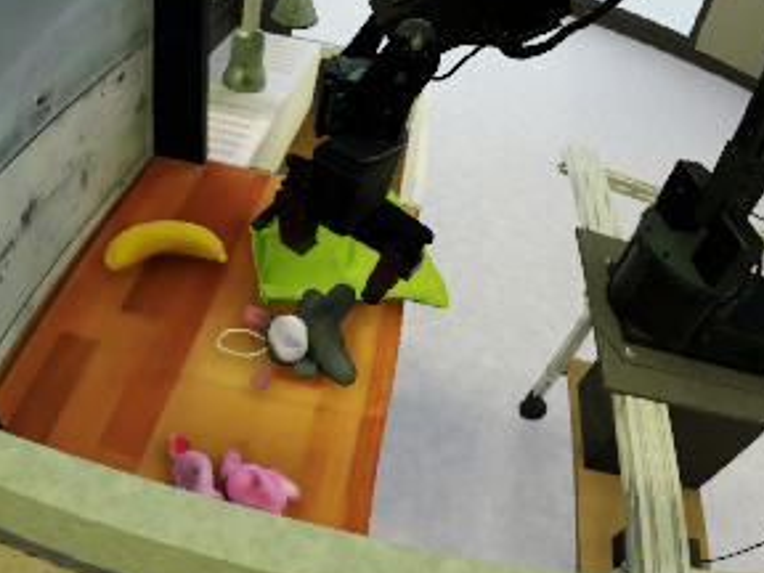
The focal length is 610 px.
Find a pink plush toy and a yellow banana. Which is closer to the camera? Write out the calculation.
Pink plush toy: at (250, 481), depth ≈ 31.2 cm
Yellow banana: at (160, 232), depth ≈ 43.3 cm
Comparison: 31.2 < 43.3
Closer: pink plush toy
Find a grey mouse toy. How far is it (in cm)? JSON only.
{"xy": [322, 330], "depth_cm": 38.6}
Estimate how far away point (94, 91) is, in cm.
38.9
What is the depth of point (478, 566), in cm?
13.2
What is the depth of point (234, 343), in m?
0.402
